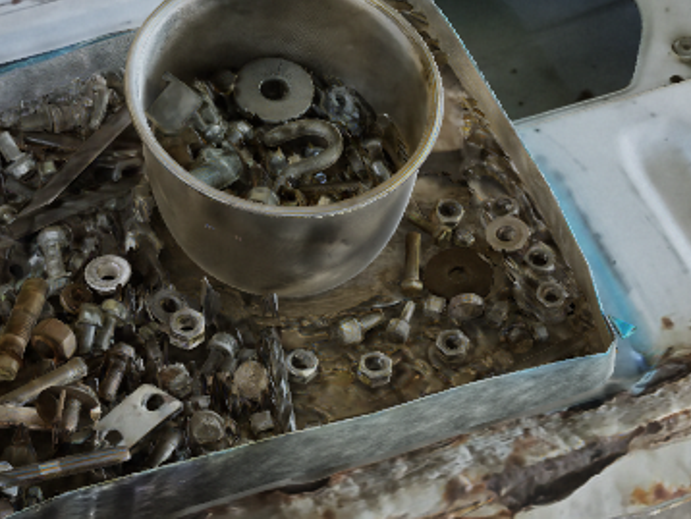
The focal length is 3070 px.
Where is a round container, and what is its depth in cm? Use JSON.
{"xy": [329, 41], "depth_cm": 138.9}
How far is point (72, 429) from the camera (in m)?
1.28
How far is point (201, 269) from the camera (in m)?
1.39
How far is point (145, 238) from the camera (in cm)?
137.3
